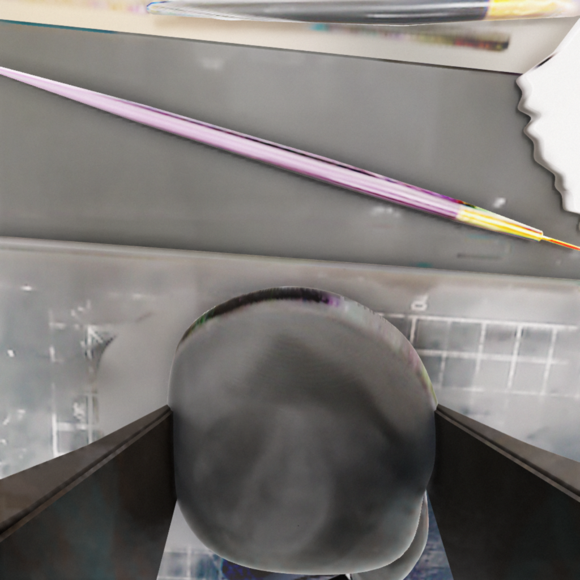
[INFO] the purple paintbrush @ <441, 208> distance to camera: 12 cm
[INFO] point <507, 500> vs point <165, 448> nearer camera: point <507, 500>
[INFO] depth of point <538, 99>: 12 cm
[INFO] depth of point <219, 2>: 13 cm
[INFO] point <291, 7> z distance from camera: 13 cm
[INFO] camera depth of point <438, 338>: 13 cm
[INFO] point <533, 105> distance from viewpoint: 12 cm
